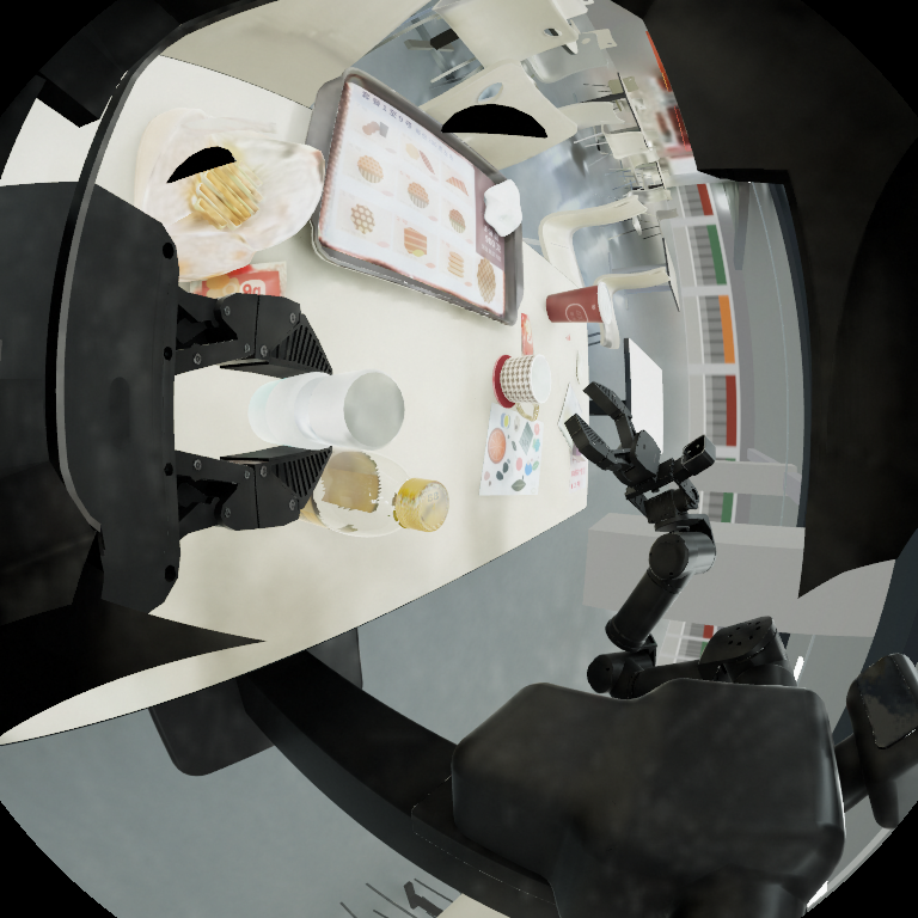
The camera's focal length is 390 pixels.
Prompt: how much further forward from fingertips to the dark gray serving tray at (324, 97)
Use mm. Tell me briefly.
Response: Around 116 millimetres to go.

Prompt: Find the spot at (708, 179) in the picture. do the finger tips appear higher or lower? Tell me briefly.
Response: In the picture, the finger tips appear lower than the spot at (708, 179).

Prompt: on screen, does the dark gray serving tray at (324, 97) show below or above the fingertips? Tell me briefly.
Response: The dark gray serving tray at (324, 97) appears above the fingertips in the camera image.

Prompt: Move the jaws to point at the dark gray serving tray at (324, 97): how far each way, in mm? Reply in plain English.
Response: 72 millimetres to the left and 353 millimetres up to line up with the dark gray serving tray at (324, 97).

